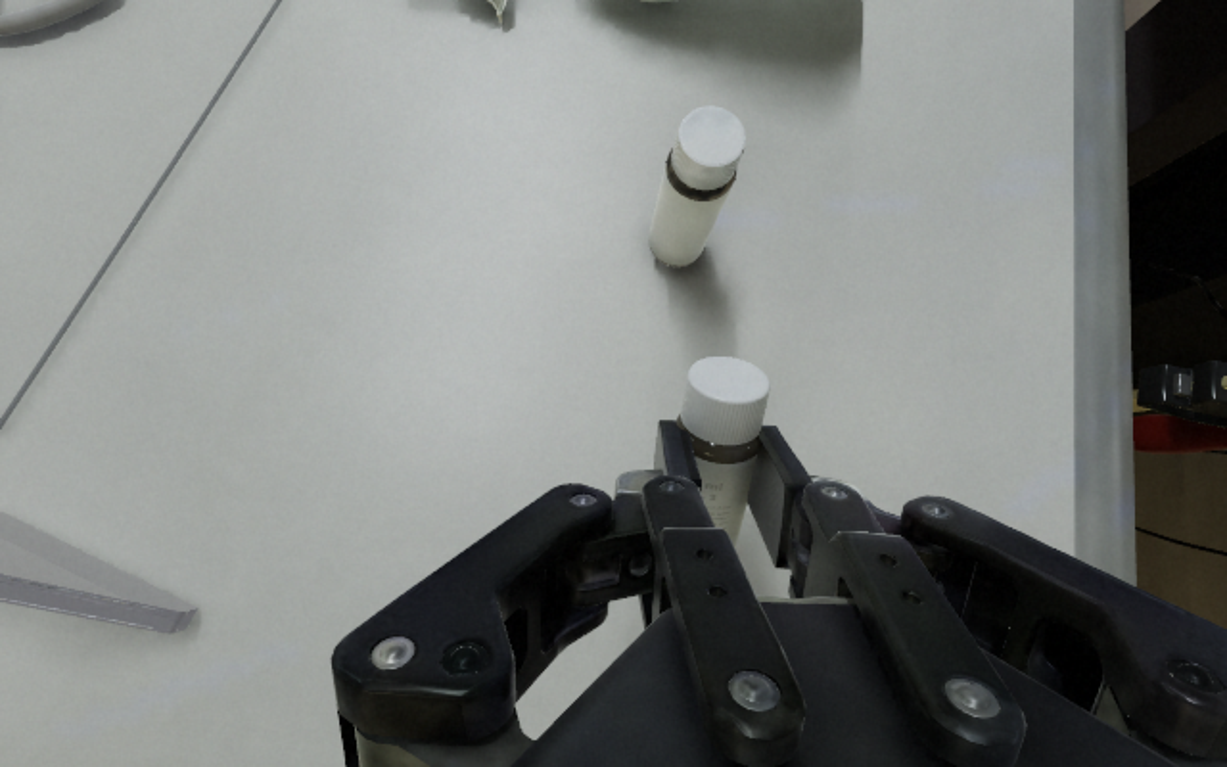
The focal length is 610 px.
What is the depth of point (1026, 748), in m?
0.073
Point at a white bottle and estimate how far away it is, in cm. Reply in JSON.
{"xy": [691, 221], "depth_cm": 21.7}
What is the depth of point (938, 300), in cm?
26.4
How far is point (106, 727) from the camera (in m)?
0.218
